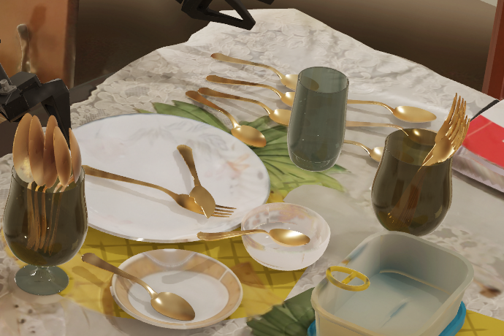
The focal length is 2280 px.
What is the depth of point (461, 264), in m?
2.489
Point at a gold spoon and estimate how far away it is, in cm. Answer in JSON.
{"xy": [289, 101], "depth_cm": 284.9}
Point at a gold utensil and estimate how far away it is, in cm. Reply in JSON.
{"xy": [93, 172], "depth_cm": 265.1}
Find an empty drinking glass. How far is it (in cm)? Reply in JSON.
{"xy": [324, 85], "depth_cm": 272.3}
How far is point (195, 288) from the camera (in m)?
2.492
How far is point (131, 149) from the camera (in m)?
2.715
